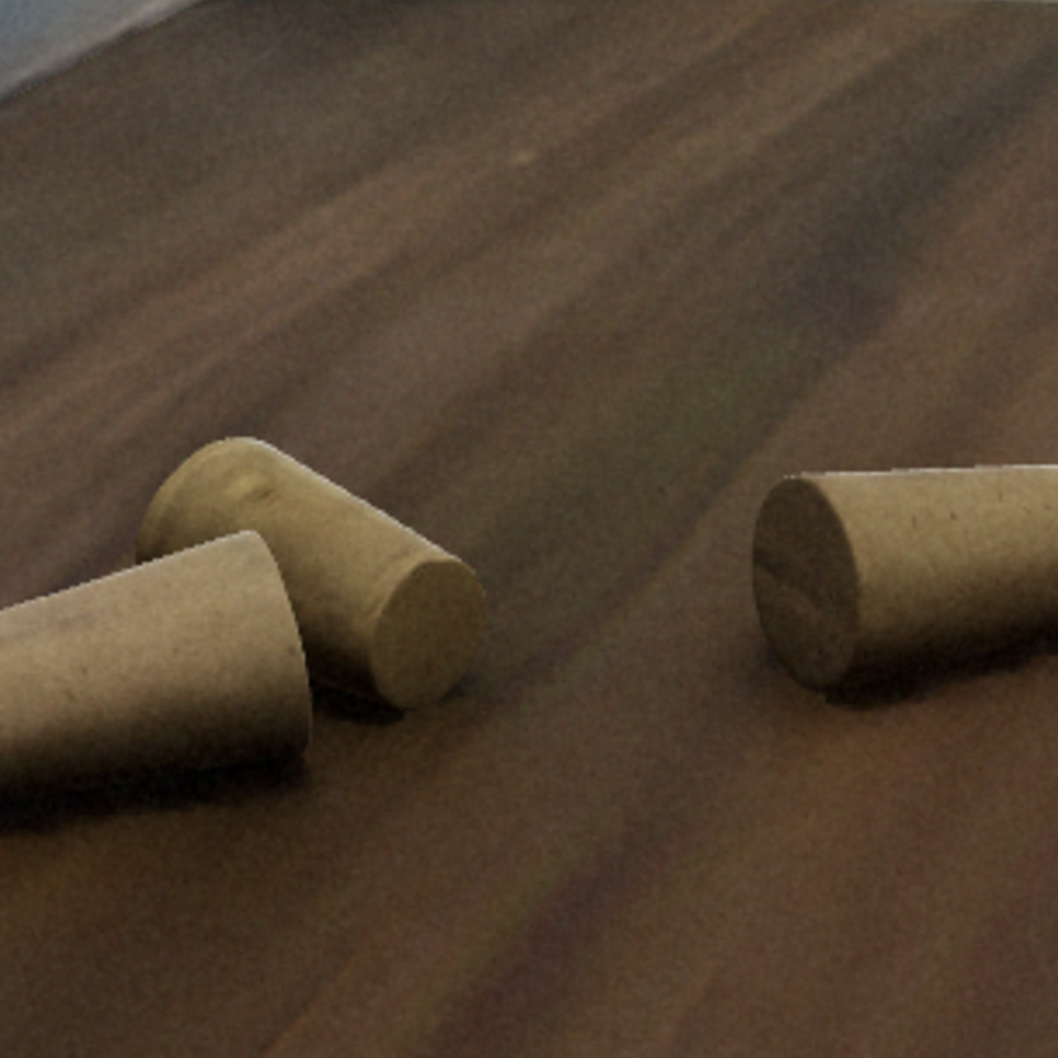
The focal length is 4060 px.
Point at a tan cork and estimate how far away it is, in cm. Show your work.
Pixel: (150, 636)
Edges: (115, 572), (150, 776)
Size in the image = √((150 - 115)² + (776 - 572)²) = 207 px
Real size ≈ 1.9 cm
Depth = focal length × real size / size in the image = 4060 × 1.9 / 207 = 37.3 cm
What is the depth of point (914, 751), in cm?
37.8
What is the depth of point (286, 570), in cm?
38.5
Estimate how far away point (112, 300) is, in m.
0.516
